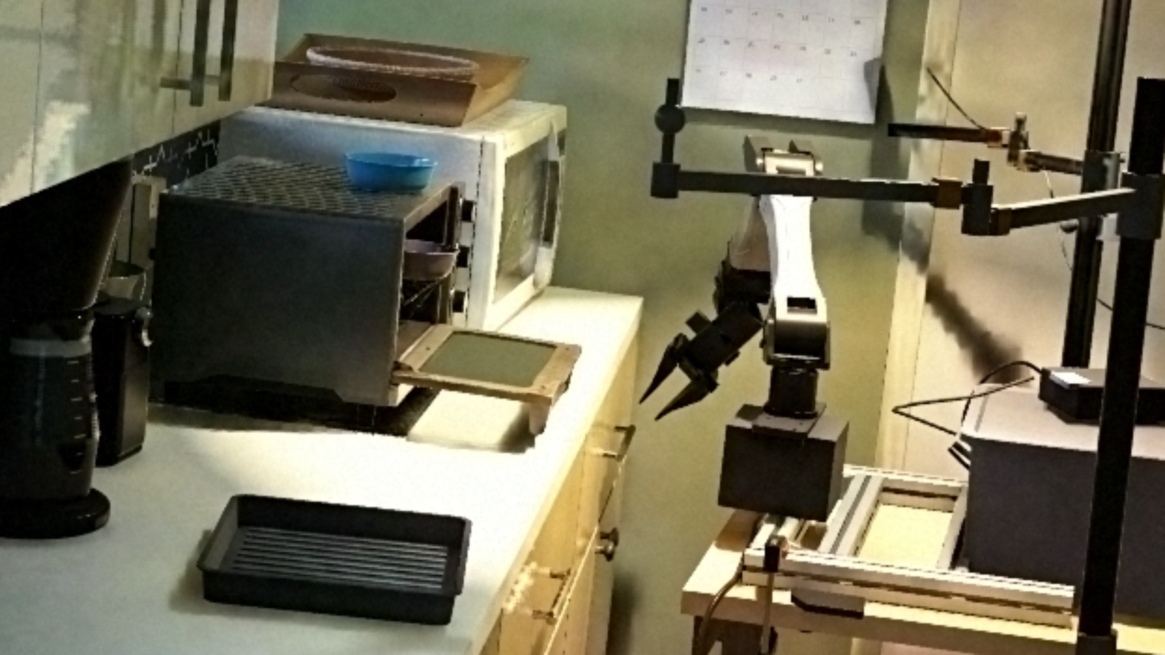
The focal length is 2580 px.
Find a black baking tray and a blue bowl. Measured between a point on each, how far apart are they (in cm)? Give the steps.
Black baking tray: at (324, 554), depth: about 252.8 cm
Blue bowl: at (412, 171), depth: about 320.2 cm
Gap in the image plane: about 40.7 cm
Depth gap = 320.2 - 252.8 = 67.4 cm
Distance = sqrt(gap in the image plane^2 + depth gap^2) = sqrt(40.7^2 + 67.4^2) = 78.7 cm
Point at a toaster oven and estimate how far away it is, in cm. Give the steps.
Pixel: (270, 277)
Edges: (353, 430), (379, 191)
Span in the image = sqrt((379 - 353)^2 + (430 - 191)^2) = 240 px
Real span: about 30.3 cm
Distance from the camera = focal length * real span / span in the image = 2580 * 30.3 / 240 = 325.7 cm
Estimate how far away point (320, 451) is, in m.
2.950
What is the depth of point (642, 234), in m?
4.126
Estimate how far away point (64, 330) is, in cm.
249.8
